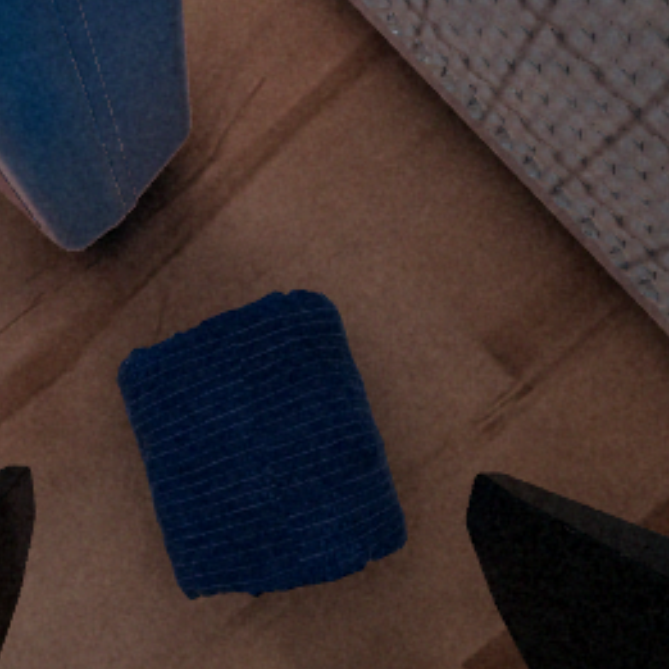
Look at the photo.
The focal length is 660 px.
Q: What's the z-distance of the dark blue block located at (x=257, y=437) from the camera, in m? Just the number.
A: 0.119
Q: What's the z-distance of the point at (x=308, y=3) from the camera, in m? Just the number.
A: 0.193
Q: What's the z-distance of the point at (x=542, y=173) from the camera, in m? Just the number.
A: 0.180
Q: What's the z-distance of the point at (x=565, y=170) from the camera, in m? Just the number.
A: 0.172
